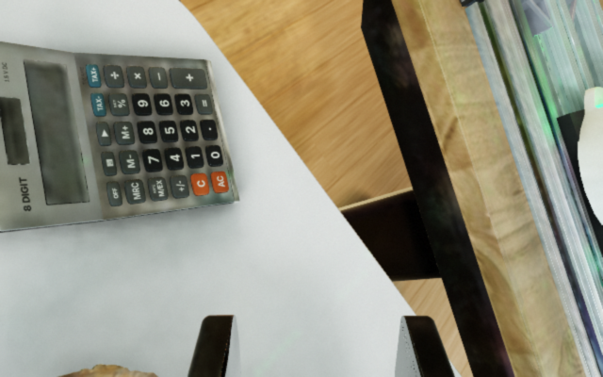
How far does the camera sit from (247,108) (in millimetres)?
367

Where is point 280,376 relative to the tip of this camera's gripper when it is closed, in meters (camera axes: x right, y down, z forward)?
(-0.018, 0.092, 0.221)

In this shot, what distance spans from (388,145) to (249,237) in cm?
118.9

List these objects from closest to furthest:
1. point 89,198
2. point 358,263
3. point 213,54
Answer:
point 89,198
point 213,54
point 358,263

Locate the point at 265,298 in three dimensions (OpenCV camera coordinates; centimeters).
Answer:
(-2.5, 7.6, 34.1)

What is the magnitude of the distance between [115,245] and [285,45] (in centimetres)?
114.1

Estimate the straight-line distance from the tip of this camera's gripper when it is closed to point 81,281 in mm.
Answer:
213

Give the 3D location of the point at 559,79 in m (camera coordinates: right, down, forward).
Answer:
(0.290, -0.123, 0.558)

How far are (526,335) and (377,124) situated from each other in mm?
1067

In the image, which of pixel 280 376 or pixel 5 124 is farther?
pixel 280 376

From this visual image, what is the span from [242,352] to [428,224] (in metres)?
0.284

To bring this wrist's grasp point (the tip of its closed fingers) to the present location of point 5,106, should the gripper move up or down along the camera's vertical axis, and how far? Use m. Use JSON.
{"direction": "up", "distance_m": 0.078}

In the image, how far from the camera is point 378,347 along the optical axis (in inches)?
15.12

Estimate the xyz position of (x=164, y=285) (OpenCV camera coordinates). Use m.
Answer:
(-0.085, 0.060, 0.306)

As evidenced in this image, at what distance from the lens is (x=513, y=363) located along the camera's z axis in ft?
1.574

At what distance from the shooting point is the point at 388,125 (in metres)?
1.503

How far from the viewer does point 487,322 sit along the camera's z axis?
1.654 feet

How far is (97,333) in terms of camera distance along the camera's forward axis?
0.280 m

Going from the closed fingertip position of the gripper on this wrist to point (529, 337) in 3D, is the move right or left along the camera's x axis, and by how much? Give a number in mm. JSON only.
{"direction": "right", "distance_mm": 209}

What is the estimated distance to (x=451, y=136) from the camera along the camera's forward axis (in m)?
0.476

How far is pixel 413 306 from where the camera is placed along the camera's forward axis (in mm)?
1396

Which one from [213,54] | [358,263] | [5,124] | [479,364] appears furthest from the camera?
[479,364]

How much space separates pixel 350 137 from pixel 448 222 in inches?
35.96

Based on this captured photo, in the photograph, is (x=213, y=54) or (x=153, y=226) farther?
(x=213, y=54)

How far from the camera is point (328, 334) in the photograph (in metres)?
0.362

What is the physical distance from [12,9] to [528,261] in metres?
0.468

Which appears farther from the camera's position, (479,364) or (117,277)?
(479,364)
